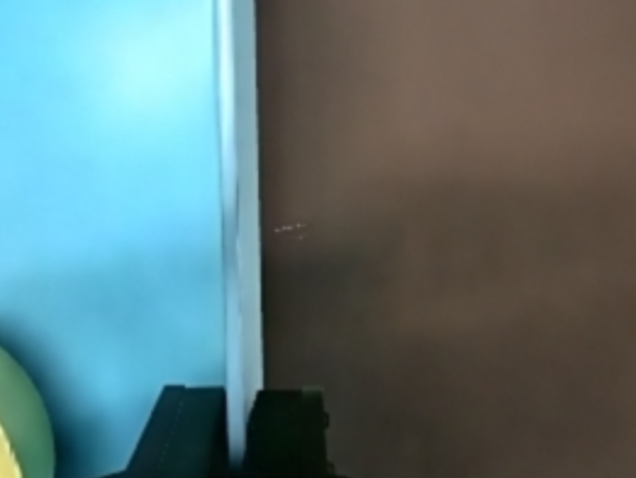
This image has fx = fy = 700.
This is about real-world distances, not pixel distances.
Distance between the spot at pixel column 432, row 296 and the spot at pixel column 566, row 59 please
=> 9.6 cm.
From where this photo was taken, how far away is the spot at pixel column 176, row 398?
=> 16.3 cm.
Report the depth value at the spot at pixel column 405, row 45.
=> 24.7 cm.
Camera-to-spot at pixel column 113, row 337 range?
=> 24.6 cm.
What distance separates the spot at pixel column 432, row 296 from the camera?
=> 26.2 cm.
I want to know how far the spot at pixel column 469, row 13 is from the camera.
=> 24.4 cm.
